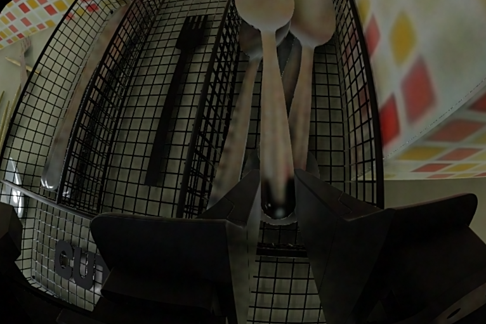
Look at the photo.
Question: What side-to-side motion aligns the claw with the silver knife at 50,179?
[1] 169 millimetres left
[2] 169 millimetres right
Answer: [1]

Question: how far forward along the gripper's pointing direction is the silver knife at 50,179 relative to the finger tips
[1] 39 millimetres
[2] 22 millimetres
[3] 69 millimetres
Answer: [2]

